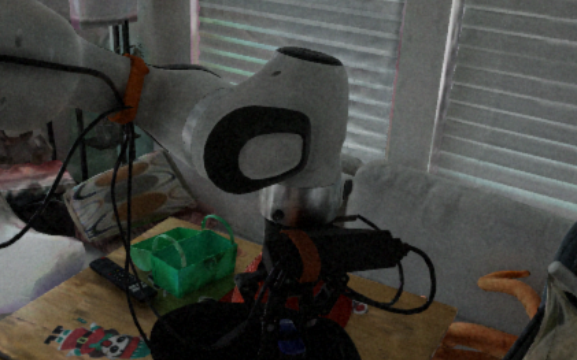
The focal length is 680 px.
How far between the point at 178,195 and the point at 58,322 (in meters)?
1.32

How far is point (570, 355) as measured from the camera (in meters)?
0.81

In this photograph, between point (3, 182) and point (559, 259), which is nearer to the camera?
point (559, 259)

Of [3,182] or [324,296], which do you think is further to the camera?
[3,182]

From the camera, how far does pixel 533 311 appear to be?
166.5 cm

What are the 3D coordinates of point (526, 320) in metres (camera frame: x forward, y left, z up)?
(1.866, -0.647, -0.385)

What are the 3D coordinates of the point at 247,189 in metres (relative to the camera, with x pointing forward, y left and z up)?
(0.642, 0.039, -0.009)

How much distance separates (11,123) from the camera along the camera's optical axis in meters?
0.50

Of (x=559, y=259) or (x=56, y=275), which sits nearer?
(x=559, y=259)

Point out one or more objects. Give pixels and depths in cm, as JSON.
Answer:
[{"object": "green box", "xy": [176, 260], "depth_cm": 118.7}]

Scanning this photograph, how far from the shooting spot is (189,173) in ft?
8.34

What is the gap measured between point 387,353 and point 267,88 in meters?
0.55

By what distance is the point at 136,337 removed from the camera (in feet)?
3.35

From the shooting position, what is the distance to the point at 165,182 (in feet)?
7.54

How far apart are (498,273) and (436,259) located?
0.21m

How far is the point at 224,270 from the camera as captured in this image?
118.9 centimetres

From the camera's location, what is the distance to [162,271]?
1133 mm

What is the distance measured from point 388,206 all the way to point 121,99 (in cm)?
149.5
